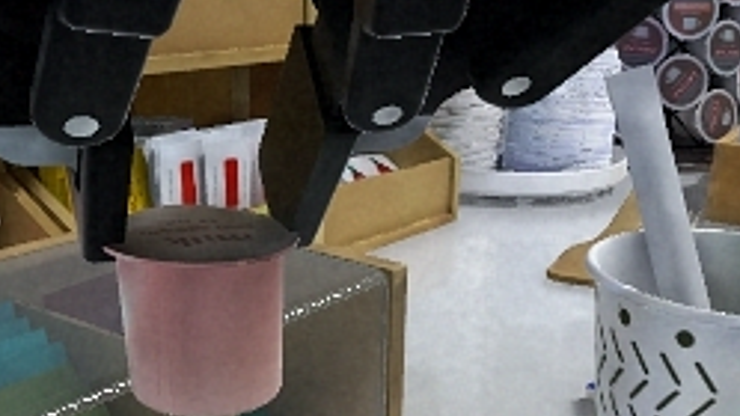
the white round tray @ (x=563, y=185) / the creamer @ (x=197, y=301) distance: 26.2 inches
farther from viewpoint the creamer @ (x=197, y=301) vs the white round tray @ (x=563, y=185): the white round tray
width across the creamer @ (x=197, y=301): 1.1 inches
